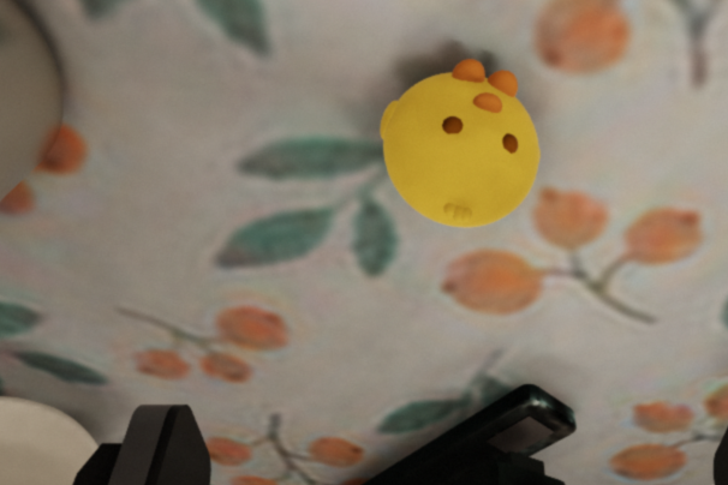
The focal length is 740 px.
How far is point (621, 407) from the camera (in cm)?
27.3
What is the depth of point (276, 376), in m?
0.262
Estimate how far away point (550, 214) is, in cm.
20.8
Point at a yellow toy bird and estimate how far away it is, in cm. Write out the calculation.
Location: (452, 167)
Opposite edges: (433, 75), (489, 223)
Apparent size = sqrt((489 - 433)**2 + (223 - 75)**2) = 158 px
Actual size ~ 3.5 cm
Distance = focal length * actual size / apparent size = 740 * 3.5 / 158 = 16.4 cm
